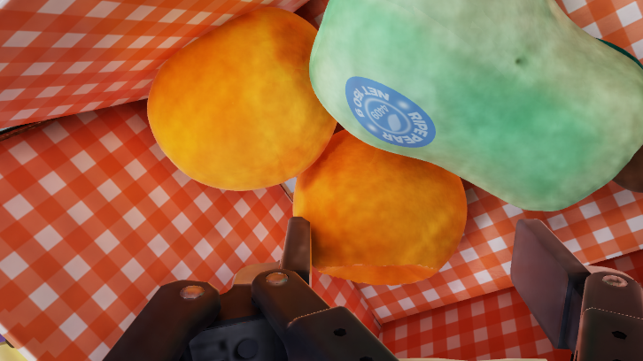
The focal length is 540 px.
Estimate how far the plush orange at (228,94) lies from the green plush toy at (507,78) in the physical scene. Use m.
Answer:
0.067
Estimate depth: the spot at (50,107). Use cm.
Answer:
13.3
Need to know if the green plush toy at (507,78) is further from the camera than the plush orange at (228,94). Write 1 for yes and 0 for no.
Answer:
0
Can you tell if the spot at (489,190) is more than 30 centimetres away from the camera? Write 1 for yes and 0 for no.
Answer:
0
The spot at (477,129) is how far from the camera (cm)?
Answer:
11.9
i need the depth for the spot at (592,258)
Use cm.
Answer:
18.2
